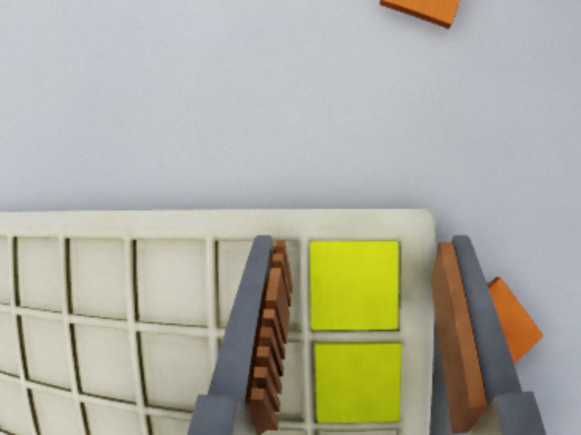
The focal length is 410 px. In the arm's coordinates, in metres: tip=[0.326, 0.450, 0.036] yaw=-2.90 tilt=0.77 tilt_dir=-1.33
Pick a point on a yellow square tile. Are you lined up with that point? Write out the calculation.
Yellow square tile: pixel (358, 276)
Where the gripper would land if it went straight down: (360, 257)
Offset right in the picture ≈ 0.000 m
Offset up in the picture ≈ -0.005 m
Picture right, in the arm's axes = (cos(yaw), sin(yaw)) = (cos(-2.90), sin(-2.90)) = (-0.971, -0.239)
Picture up, in the arm's axes = (-sin(yaw), cos(yaw)) = (0.239, -0.971)
Move = offset right · picture right + offset up · picture up = 0.000 · (-0.971, -0.239) + (-0.005) · (0.239, -0.971) = (-0.001, 0.005) m
New position = tip + move = (0.326, 0.450) + (-0.001, 0.005) = (0.325, 0.455) m
Distance to move = √((-0.001)² + 0.005²) = 0.005 m
Lined up (within 0.02 m)? 0.005 < 0.02, so yes
